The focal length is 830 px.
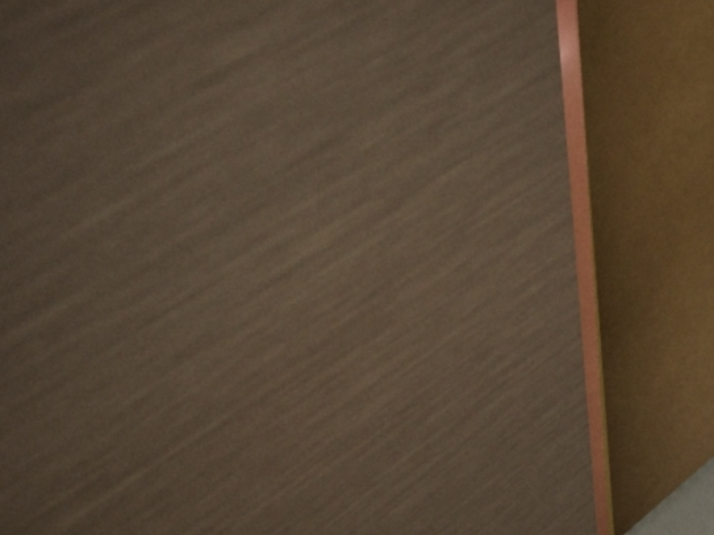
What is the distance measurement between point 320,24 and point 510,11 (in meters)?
0.105

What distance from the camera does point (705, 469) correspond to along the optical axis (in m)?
0.849

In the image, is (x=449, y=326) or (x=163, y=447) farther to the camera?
(x=449, y=326)

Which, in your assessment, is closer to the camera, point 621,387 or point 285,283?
point 285,283

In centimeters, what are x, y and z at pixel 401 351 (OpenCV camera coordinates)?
(2.5, 4.7, 46.5)

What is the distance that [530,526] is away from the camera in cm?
66.3

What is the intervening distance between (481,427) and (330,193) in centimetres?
24.0

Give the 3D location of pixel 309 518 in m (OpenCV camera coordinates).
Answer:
(-0.028, 0.148, 0.492)

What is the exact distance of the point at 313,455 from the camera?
0.466 metres

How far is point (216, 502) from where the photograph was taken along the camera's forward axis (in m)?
0.440

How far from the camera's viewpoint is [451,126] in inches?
15.85

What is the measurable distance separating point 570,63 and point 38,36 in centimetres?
26.8

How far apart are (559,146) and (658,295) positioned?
0.690 feet

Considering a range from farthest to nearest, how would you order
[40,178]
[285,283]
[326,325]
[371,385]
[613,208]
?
[613,208] > [371,385] > [326,325] > [285,283] > [40,178]

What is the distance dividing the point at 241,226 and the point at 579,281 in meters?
0.263

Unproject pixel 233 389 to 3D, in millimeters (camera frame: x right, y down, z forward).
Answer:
(-60, 59, 407)

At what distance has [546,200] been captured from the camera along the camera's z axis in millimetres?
472

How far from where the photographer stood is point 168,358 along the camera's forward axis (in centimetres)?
37.5

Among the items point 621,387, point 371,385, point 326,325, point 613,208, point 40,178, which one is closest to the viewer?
point 40,178

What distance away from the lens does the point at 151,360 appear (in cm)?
37.0

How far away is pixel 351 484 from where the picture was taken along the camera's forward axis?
499 mm

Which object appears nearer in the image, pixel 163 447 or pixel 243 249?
pixel 243 249

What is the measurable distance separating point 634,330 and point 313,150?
1.161 feet
